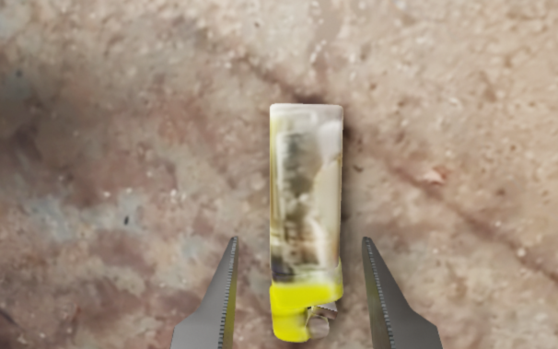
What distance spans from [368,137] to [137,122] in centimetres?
8.3

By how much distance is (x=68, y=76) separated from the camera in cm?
13.5

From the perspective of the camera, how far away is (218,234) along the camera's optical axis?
14.2 centimetres

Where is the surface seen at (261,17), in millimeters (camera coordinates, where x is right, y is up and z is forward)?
(-6, 54, 131)

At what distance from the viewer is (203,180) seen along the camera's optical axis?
139 mm

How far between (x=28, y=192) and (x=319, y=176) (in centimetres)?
10.8

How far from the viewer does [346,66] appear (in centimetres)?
13.2

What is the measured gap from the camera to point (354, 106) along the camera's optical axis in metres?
0.134

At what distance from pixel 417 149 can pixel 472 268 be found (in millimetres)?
50

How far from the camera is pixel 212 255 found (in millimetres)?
143

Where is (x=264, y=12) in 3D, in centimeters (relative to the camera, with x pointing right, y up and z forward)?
(-0.5, 5.6, 13.0)

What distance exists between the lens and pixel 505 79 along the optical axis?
0.430 ft

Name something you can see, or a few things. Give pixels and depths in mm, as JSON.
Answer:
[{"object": "lighter", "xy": [304, 163], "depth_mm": 125}]

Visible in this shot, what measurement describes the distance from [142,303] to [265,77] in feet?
0.317

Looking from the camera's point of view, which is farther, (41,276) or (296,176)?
(41,276)

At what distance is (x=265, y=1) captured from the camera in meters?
0.130
